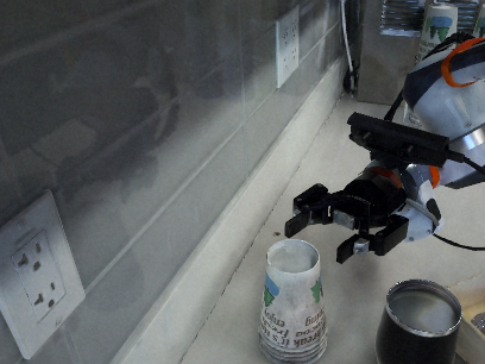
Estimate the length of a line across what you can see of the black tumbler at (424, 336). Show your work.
Actual size ≈ 8.5 cm
Endpoints: (378, 325), (456, 344)
Apparent size = √((456 - 378)² + (344 - 325)²) = 80 px
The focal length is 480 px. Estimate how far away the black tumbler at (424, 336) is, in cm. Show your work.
Distance = focal length · actual size / apparent size = 480 · 8.5 / 80 = 51.0 cm
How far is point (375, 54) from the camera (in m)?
1.20
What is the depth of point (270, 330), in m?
0.58
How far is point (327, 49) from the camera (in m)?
1.14
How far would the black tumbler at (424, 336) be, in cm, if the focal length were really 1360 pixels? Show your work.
Distance = focal length · actual size / apparent size = 1360 · 8.5 / 80 = 144.5 cm
